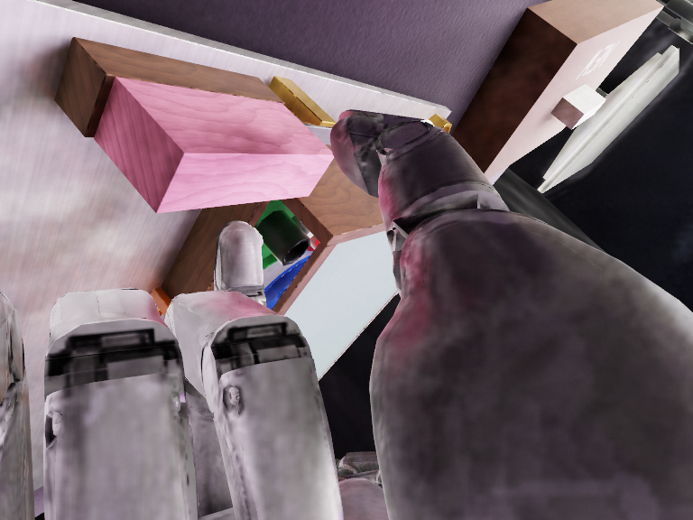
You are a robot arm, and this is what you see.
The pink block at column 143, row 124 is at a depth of 11 centimetres.
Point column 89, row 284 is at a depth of 19 centimetres.
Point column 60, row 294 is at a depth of 18 centimetres.
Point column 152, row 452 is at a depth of 5 centimetres.
